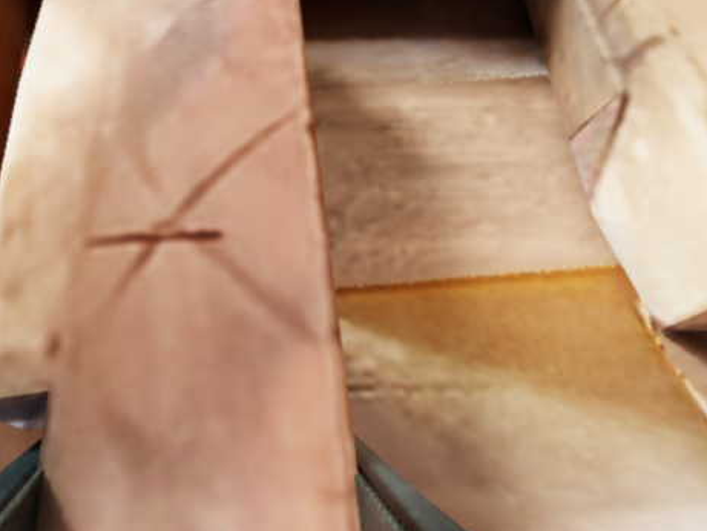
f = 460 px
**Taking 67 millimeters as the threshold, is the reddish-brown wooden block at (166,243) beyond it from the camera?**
yes

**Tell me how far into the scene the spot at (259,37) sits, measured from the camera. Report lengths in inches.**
around 4.5 inches

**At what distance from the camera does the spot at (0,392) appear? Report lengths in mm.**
around 63 millimeters

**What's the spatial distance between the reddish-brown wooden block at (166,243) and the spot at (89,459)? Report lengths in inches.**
around 1.7 inches

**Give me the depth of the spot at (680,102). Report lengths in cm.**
around 17.3 centimeters

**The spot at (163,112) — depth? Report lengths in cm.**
around 9.7 centimeters

